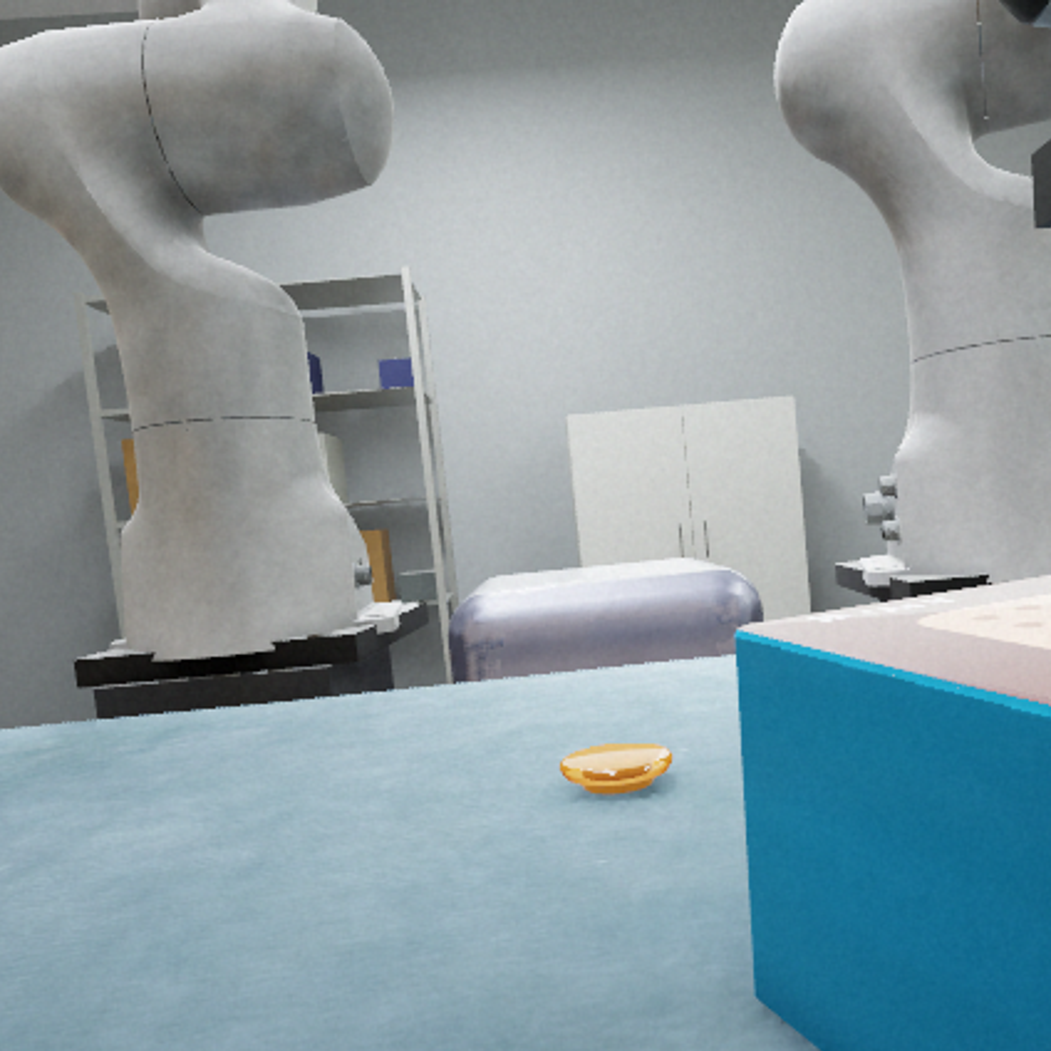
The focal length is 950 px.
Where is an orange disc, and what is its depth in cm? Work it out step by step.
Position in the image: (625, 774)
Opposite edges: (560, 768), (666, 768)
Size in pixels = 666 - 560 = 106 px
Actual size ~ 2.7 cm
Depth = focal length * actual size / size in pixels = 950 * 2.7 / 106 = 24.2 cm
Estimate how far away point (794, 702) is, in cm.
11.8
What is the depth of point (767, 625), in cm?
12.8
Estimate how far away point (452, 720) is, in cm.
35.8
